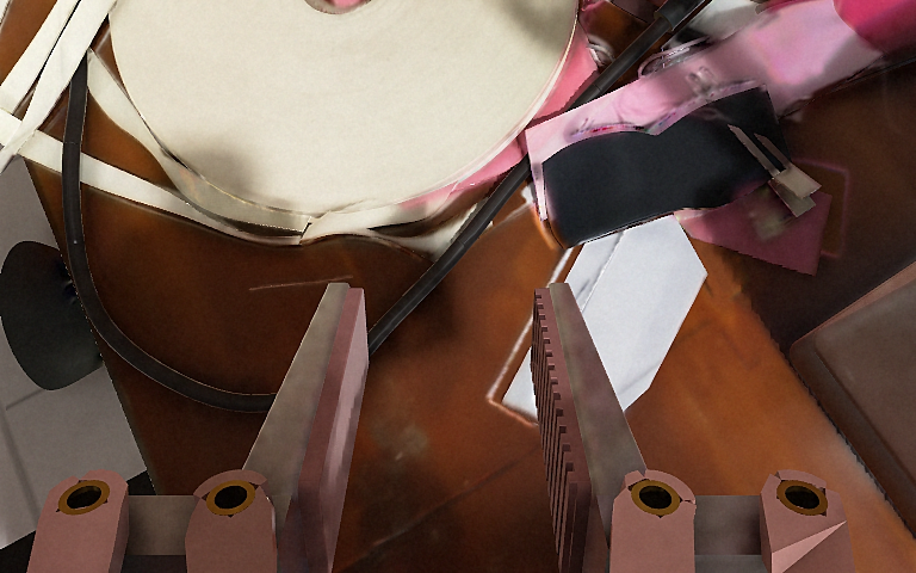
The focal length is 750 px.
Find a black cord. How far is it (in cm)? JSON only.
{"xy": [117, 342], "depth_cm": 24.5}
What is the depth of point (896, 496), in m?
0.221
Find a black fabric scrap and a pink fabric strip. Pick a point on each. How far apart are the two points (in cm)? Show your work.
Black fabric scrap: at (631, 191), depth ≈ 25.4 cm
Pink fabric strip: at (811, 66), depth ≈ 26.1 cm
Difference across the image ≈ 7.9 cm
Depth difference = 26.1 - 25.4 = 0.7 cm
Total distance = √(difference across the image² + depth difference²) = √(7.9² + 0.7²) = 7.9 cm
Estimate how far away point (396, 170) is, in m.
0.252
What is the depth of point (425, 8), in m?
0.265
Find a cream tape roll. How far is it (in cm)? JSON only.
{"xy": [247, 73], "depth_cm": 26.4}
